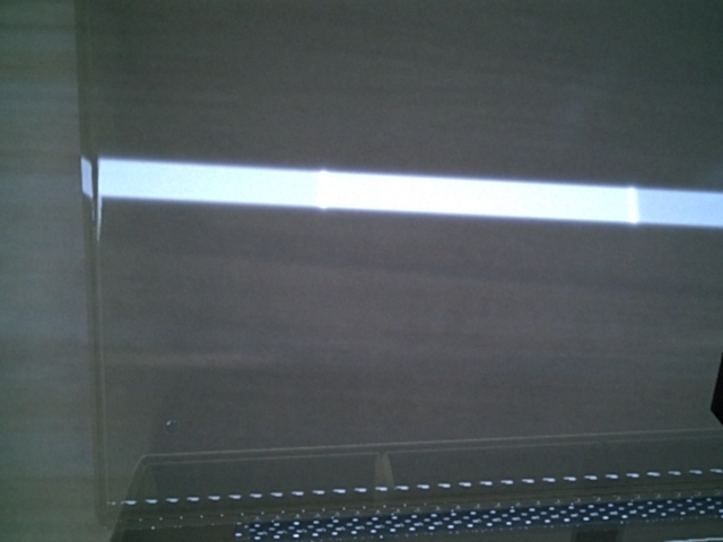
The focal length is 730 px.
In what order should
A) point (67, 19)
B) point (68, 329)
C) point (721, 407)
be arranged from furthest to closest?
point (68, 329)
point (67, 19)
point (721, 407)

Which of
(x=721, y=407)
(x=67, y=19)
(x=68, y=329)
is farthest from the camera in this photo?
(x=68, y=329)

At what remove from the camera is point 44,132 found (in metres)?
0.158

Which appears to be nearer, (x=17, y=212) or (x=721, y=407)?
(x=721, y=407)

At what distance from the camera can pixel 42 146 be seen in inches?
6.28

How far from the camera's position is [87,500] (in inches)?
7.67

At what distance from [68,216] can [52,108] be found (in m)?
0.024

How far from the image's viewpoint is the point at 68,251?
169 millimetres

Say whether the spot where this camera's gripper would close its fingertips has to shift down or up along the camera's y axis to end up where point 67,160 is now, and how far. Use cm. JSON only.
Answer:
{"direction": "up", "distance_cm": 3.2}

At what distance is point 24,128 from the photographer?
0.158 m

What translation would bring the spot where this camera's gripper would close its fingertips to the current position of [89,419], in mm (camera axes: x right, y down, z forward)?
(-67, 30, 104)

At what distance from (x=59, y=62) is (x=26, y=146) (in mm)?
20

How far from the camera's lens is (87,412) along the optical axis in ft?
0.607

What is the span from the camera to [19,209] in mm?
164

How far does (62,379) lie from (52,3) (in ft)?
0.288

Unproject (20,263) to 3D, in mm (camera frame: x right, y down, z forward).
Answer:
(-78, -2, 169)

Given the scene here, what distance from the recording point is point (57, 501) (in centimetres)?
19.4

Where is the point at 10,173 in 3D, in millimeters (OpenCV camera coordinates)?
(-77, -21, 161)

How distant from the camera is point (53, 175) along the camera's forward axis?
0.531 ft

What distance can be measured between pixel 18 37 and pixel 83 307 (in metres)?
0.062

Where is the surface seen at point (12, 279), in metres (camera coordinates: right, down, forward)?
(-0.081, 0.002, 0.170)

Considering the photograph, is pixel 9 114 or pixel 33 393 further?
pixel 33 393

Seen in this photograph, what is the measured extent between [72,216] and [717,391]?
0.450 feet

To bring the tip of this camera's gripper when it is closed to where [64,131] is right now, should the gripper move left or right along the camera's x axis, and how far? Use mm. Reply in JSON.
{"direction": "left", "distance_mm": 63}

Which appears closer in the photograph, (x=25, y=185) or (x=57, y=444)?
(x=25, y=185)

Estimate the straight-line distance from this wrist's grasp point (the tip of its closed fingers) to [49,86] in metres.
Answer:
0.109
